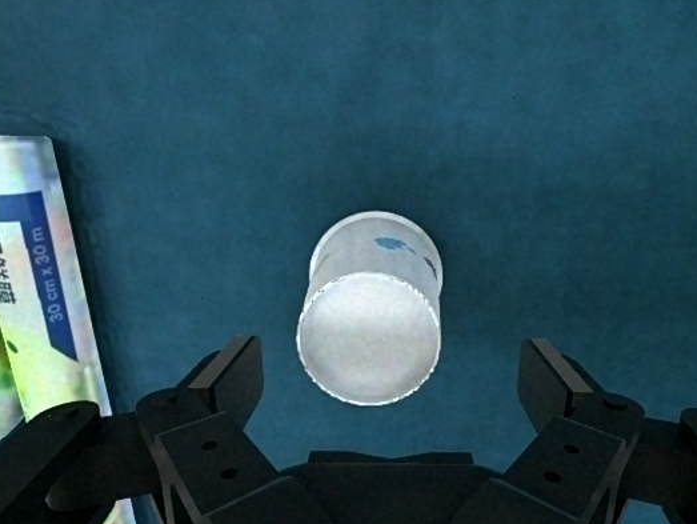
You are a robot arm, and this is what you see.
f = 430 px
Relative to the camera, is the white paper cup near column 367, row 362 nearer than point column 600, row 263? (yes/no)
Yes.

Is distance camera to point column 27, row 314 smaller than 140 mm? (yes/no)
No.

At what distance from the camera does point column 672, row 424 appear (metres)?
0.090 m.

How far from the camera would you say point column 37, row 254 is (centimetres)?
22.3 cm.

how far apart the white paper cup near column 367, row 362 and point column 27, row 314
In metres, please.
0.172 m.

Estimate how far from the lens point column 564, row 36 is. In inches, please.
8.0 in.

